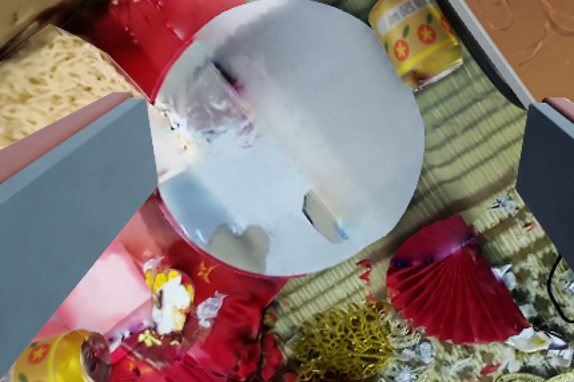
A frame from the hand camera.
Q: Jaw opening for the small red fan at <430, 265> (inches)?
A: 4.3 in
Q: Guess how far the white disc is from the lens. Use inches.
A: 18.6 in
